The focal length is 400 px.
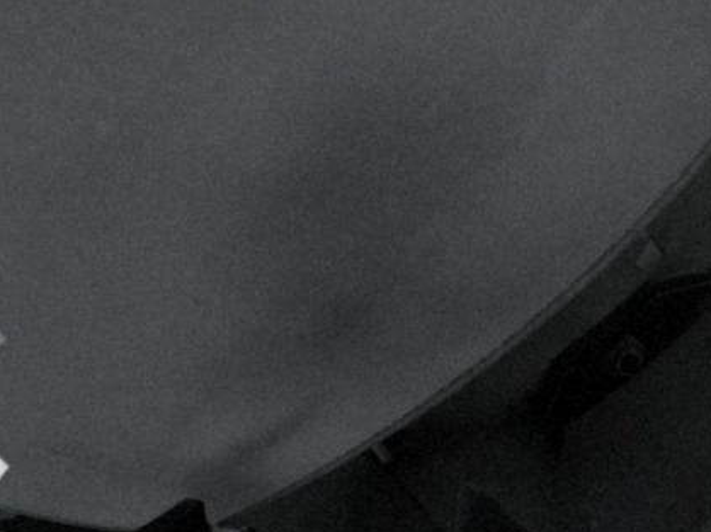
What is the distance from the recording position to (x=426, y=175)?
0.155 meters

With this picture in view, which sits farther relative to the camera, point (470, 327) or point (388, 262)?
point (470, 327)

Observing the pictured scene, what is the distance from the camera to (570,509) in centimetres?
73.5

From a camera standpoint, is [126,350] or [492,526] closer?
[492,526]

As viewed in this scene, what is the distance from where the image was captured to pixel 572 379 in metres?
0.751

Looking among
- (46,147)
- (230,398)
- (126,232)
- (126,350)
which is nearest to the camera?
(46,147)

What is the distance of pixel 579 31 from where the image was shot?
0.122 m

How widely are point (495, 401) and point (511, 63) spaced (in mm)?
956

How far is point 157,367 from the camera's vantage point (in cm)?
19.4

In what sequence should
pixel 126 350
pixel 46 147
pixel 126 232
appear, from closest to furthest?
pixel 46 147, pixel 126 232, pixel 126 350

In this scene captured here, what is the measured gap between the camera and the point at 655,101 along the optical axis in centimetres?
15.6

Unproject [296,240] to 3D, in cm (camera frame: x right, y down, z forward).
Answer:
(-2.4, -1.0, 16.1)

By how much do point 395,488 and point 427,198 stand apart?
1.172 meters

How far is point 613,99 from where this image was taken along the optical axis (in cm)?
15.0

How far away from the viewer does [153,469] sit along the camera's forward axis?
0.962ft

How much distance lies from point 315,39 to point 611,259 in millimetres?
244

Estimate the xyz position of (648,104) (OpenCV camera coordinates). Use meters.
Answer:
(0.152, -0.082, 0.157)

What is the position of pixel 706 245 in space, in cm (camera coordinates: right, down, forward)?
(78.7, -3.9, 65.7)

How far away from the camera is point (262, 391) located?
0.236 metres

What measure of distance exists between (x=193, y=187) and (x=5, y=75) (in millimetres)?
78

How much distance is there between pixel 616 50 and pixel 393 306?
0.167 m

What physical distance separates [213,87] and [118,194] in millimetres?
52
